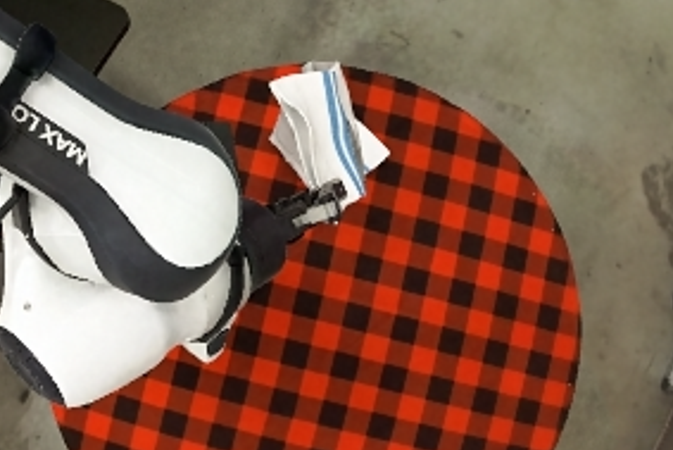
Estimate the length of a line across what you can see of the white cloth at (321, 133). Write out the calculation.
Real size ≈ 14.0 cm
Edges: (290, 76), (358, 199)
Apparent size = √((358 - 290)² + (199 - 76)²) = 141 px
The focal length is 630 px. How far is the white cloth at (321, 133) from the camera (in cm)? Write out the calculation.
Depth = focal length · real size / apparent size = 630 · 14.0 / 141 = 62.6 cm
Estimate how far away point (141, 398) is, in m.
0.972
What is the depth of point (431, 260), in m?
1.003
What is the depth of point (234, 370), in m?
0.979
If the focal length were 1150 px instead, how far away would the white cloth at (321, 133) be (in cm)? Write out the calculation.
Depth = focal length · real size / apparent size = 1150 · 14.0 / 141 = 114.2 cm
